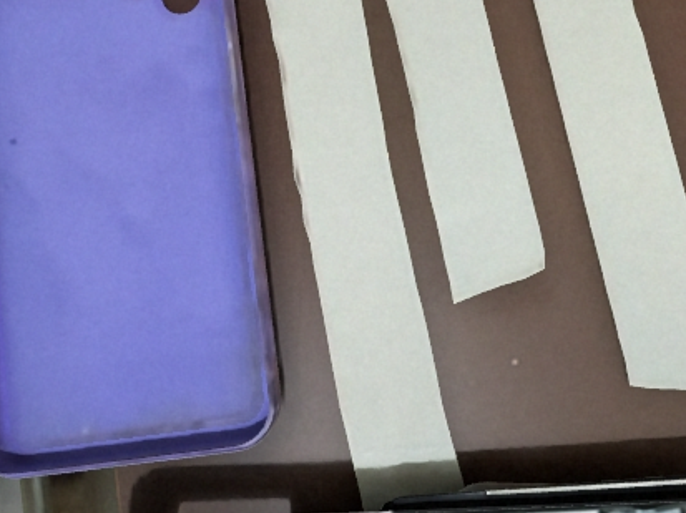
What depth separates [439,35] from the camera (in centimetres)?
15.2

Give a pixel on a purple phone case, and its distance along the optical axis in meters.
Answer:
(85,178), 0.157 meters

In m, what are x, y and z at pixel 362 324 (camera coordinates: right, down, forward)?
(0.005, 0.017, 0.152)

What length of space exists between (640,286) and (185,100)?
0.424 feet

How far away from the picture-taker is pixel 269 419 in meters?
0.144

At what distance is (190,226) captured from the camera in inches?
6.10

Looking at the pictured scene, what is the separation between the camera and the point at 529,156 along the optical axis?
154mm

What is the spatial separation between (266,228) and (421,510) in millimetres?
78

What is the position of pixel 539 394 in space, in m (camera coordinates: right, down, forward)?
(0.051, 0.035, 0.153)

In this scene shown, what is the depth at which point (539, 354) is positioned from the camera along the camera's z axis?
0.153 meters

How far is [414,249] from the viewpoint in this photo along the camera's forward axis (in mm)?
155

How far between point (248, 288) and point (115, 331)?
0.037 m

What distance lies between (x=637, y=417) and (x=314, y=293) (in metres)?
0.088

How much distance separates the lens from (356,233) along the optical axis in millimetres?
153

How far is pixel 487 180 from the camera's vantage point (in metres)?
0.151
